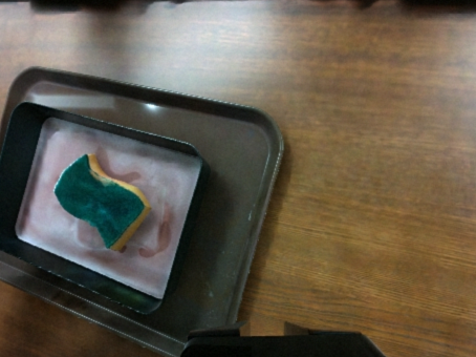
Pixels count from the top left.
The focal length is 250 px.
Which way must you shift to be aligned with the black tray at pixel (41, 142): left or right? Left.
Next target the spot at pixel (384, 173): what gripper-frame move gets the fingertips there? Right by 12.4 centimetres, up by 12.1 centimetres and forward by 8.8 centimetres.
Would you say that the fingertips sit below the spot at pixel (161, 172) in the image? Yes.
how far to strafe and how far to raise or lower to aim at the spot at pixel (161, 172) Left by 11.9 centimetres and up by 12.9 centimetres.
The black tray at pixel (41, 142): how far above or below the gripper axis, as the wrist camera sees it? Up by 17.7 centimetres.
